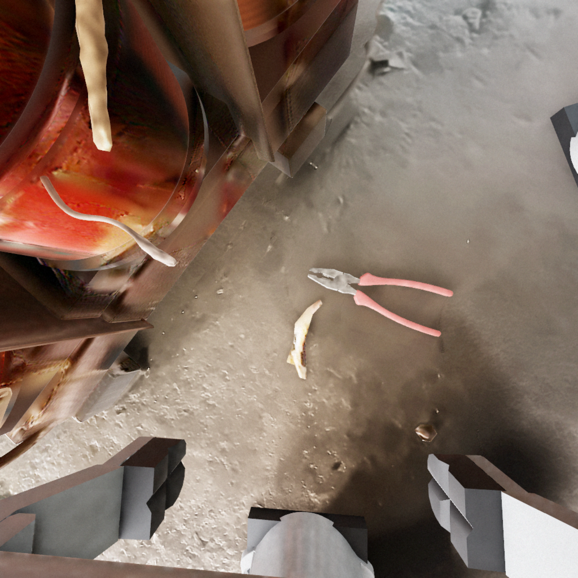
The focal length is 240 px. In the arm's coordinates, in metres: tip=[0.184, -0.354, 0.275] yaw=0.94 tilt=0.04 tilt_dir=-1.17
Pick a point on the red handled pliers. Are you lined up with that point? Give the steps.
Red handled pliers: at (340, 286)
Spot straight below the gripper: (307, 336)
Gap right in the image ≈ 0.048 m
Gap up in the image ≈ 0.080 m
Image right, in the arm's axes = (cos(yaw), sin(yaw)) = (cos(0.94), sin(0.94)) = (0.590, 0.808)
Image up, in the arm's axes = (-sin(yaw), cos(yaw)) = (-0.808, 0.590)
Move = gap right × image right + gap up × image up = 0.048 × (0.590, 0.808) + 0.080 × (-0.808, 0.590) = (-0.036, 0.086) m
Goal = tip + move = (0.184, -0.354) + (-0.036, 0.086) = (0.148, -0.268) m
Distance to move = √((-0.036)² + 0.086²) = 0.093 m
Lined up (within 0.02 m)? 0.093 ≥ 0.02, so no
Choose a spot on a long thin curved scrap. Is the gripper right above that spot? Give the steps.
Long thin curved scrap: at (297, 355)
Spot straight below the gripper: (307, 336)
Gap right in the image ≈ -0.014 m
Gap up in the image ≈ -0.028 m
Image right, in the arm's axes = (cos(yaw), sin(yaw)) = (cos(0.94), sin(0.94)) = (0.590, 0.808)
Image up, in the arm's axes = (-sin(yaw), cos(yaw)) = (-0.808, 0.590)
Move = gap right × image right + gap up × image up = -0.014 × (0.590, 0.808) + (-0.028) × (-0.808, 0.590) = (0.014, -0.028) m
Goal = tip + move = (0.184, -0.354) + (0.014, -0.028) = (0.198, -0.382) m
Distance to move = √(0.014² + (-0.028)²) = 0.031 m
Lined up (within 0.02 m)? 0.031 ≥ 0.02, so no
